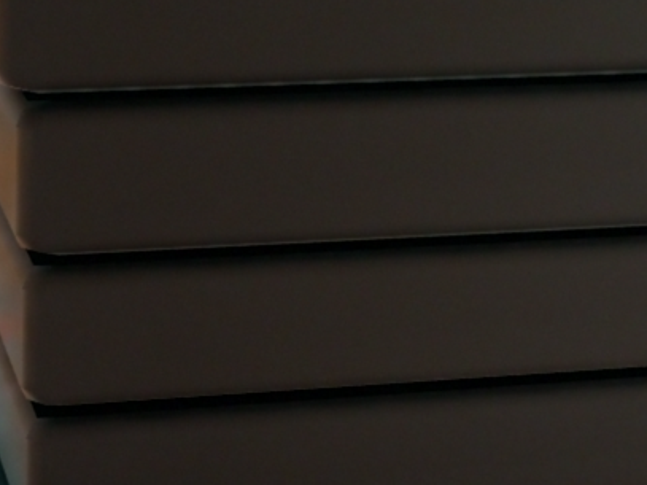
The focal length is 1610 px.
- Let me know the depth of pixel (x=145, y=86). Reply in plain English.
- The camera is 165 mm from pixel (x=145, y=86).
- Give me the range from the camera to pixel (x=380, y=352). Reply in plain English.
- Approximately 183 mm.
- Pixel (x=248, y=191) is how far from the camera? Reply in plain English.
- The depth is 171 mm.
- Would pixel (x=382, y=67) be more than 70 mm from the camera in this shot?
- yes
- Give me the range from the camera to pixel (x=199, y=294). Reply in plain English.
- I'd say 173 mm.
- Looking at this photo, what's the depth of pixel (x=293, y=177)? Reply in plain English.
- Maybe 172 mm.
